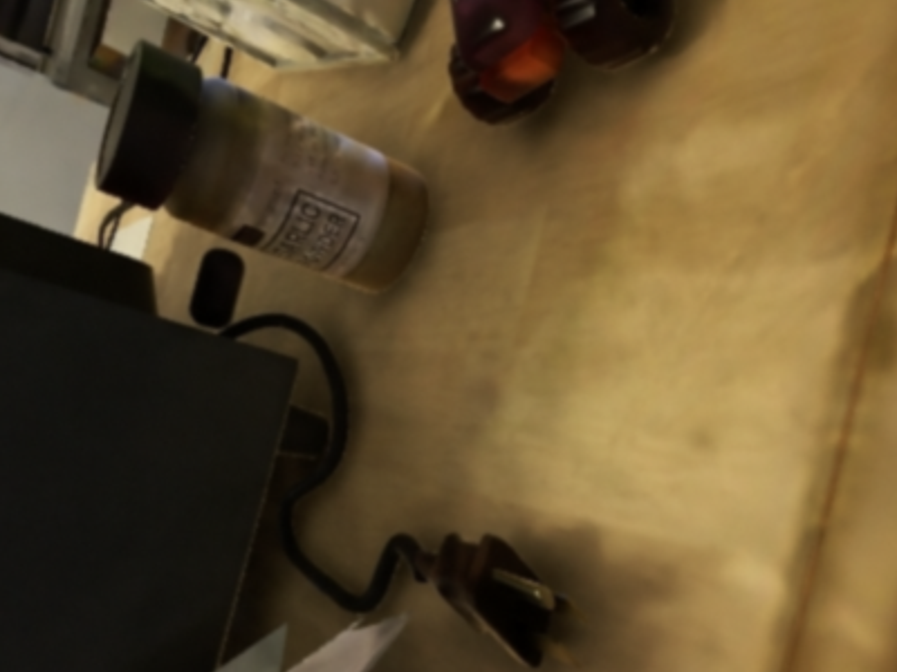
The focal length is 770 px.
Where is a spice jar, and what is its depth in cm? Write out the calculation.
Position in the image: (250, 198)
Opposite edges: (190, 145), (421, 239)
Span in the image = √((421 - 190)² + (239 - 145)²) = 249 px
True span ≈ 8.0 cm
Distance = focal length · true span / span in the image = 770 · 8.0 / 249 = 24.7 cm
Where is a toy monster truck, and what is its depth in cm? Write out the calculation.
Position in the image: (606, 16)
Opposite edges: (453, 20), (672, 20)
Span in the image = 672 - 453 = 219 px
True span ≈ 5.1 cm
Distance = focal length · true span / span in the image = 770 · 5.1 / 219 = 17.9 cm
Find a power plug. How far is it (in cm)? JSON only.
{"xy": [472, 570], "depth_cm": 16.8}
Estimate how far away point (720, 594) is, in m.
0.14
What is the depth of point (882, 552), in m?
0.12
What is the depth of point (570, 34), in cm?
17.9
